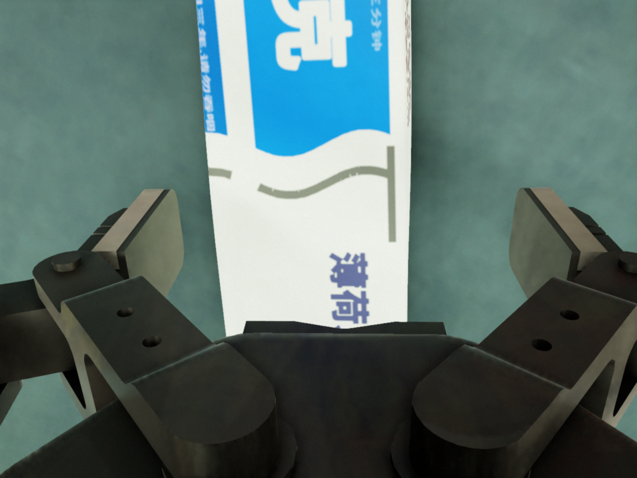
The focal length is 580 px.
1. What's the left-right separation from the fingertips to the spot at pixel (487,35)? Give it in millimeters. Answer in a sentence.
Centering the tool tip on the spot at pixel (487,35) calls for a sideways translation of 46 millimetres right.
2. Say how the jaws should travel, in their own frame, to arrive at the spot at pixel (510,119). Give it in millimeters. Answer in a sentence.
Expressed in the hand's own frame, the displacement to the spot at pixel (510,119) is 57 millimetres right, 12 millimetres up and 57 millimetres forward.
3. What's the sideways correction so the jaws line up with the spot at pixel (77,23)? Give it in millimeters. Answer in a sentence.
To line the gripper up with the spot at pixel (77,23), it needs to move 89 millimetres left.
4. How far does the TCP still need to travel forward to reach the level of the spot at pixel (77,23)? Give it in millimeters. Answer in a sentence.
Moving straight along its axis, the tool tip reaches the level of the spot at pixel (77,23) after 58 millimetres.
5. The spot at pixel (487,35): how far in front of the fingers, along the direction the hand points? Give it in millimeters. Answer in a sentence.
Ignoring sideways offset, the spot at pixel (487,35) is ahead of the fingertips along the tool axis by 57 millimetres.
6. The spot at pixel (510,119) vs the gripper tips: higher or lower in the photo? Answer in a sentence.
The spot at pixel (510,119) is higher in the photo.
